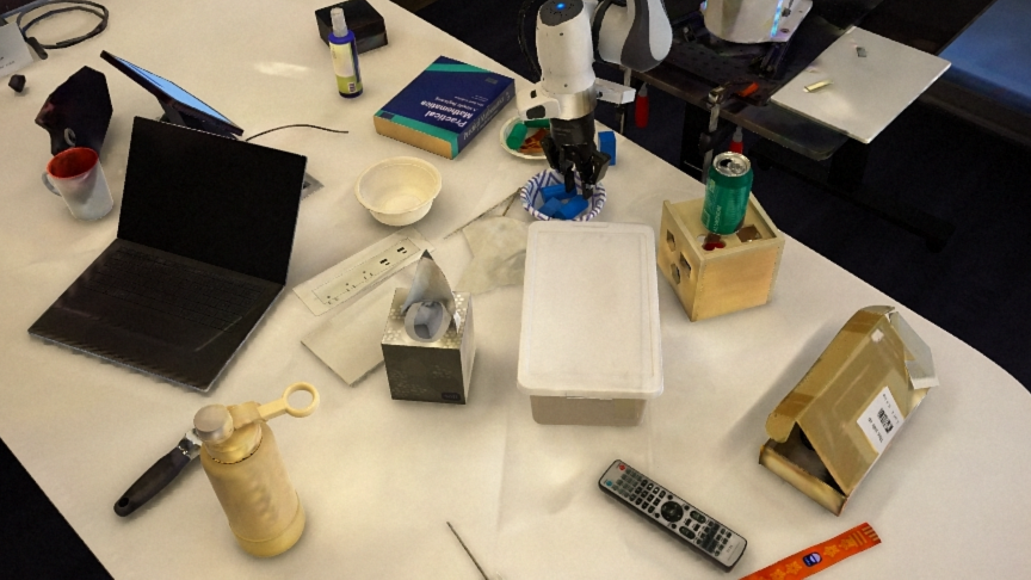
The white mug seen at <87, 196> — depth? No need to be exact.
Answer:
1.7 meters.
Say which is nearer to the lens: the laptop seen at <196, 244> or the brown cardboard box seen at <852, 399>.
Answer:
The brown cardboard box.
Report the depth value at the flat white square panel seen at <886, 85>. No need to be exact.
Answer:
1.7 meters.
